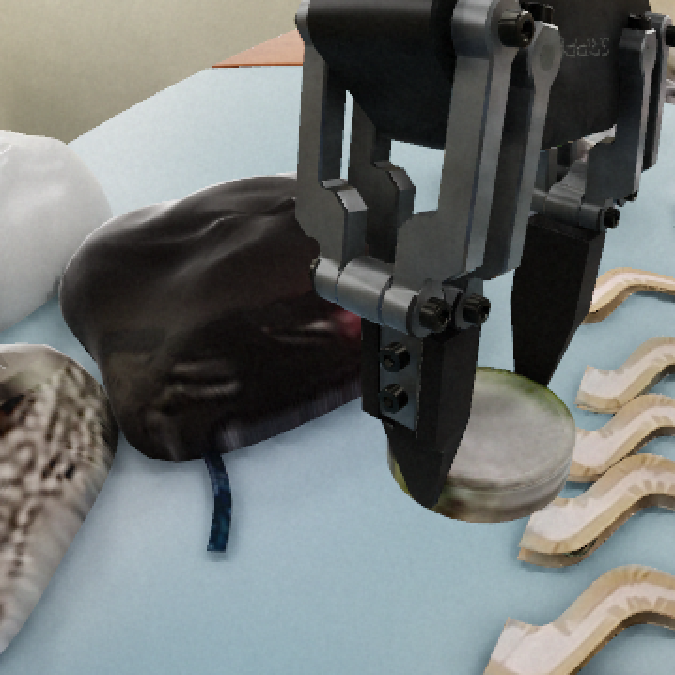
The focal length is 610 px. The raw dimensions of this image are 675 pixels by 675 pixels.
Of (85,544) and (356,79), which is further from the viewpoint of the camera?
(85,544)

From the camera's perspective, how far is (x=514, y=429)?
0.157 m

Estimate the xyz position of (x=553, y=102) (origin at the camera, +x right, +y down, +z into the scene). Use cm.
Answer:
(3.8, -4.4, 10.2)

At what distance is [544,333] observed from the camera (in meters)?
0.166

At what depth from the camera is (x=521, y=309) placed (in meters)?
0.169

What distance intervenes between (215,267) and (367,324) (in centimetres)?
27.4

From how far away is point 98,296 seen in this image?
0.420 meters

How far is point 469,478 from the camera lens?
0.471 ft

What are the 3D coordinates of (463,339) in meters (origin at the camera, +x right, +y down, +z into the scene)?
(0.023, 0.000, 0.112)

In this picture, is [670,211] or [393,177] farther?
[670,211]

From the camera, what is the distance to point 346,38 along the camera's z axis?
0.272ft

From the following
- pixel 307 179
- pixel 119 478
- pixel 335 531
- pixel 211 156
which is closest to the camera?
pixel 307 179

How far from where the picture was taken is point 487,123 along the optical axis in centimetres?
7.7

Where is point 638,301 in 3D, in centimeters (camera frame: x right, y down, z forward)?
(23.6, -3.3, 44.0)

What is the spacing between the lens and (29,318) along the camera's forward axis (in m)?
0.492

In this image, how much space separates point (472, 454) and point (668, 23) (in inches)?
4.67

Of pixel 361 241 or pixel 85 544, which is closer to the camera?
pixel 361 241

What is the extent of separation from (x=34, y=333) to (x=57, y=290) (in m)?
0.058

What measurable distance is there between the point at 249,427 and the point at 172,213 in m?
0.202

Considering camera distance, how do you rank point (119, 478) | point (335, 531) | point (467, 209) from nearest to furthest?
point (467, 209) → point (335, 531) → point (119, 478)

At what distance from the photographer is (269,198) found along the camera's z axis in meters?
0.451

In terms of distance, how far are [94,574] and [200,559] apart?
6.1cm

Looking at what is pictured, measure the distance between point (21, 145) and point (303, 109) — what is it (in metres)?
0.534
